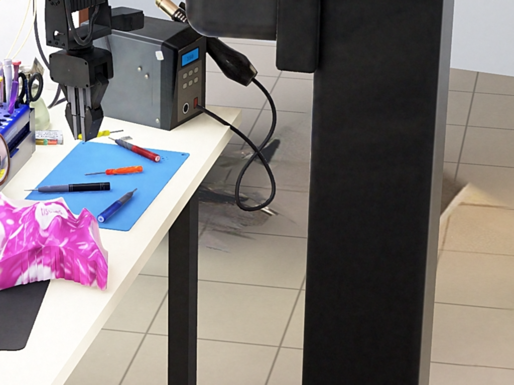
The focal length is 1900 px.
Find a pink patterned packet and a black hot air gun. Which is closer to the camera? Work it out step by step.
Pink patterned packet: pixel (48, 227), depth ≈ 262.9 cm
Black hot air gun: pixel (232, 59), depth ≈ 322.8 cm
Compare the depths: 262.9 < 322.8
Closer: pink patterned packet
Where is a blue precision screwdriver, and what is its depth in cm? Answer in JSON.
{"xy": [105, 215], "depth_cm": 282.1}
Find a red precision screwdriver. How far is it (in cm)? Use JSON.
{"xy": [140, 151], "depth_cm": 307.2}
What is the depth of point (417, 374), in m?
2.833
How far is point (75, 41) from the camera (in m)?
2.745
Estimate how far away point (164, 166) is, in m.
3.039
